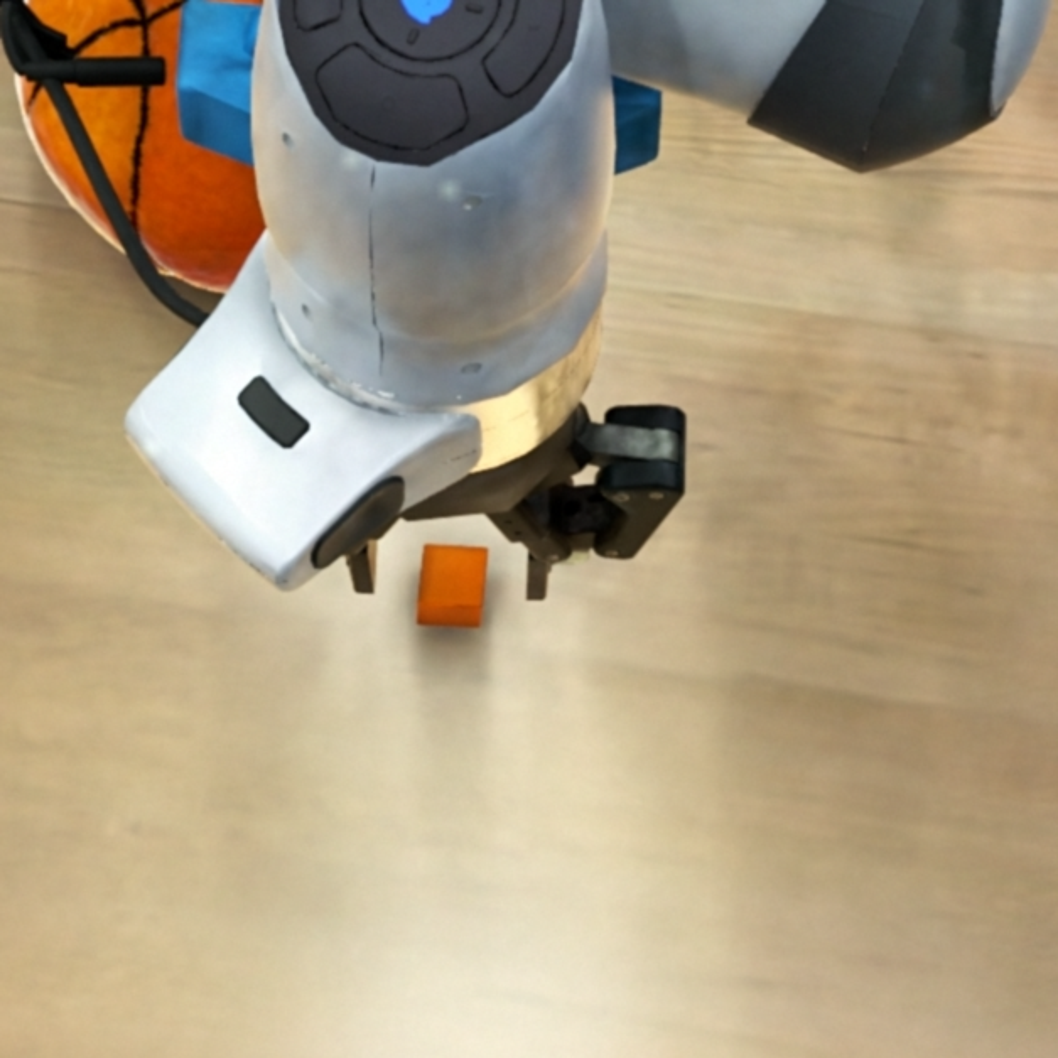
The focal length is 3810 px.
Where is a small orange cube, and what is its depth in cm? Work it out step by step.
Location: (449, 593)
Opposite edges: (449, 625), (454, 545)
Size in pixels = sqrt((454 - 449)**2 + (625 - 545)**2) = 80 px
Physical size ~ 2.6 cm
Distance = focal length * physical size / size in pixels = 3810 * 2.6 / 80 = 123.8 cm
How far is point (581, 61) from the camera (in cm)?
85.9
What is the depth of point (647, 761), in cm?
119.3
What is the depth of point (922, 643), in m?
1.211
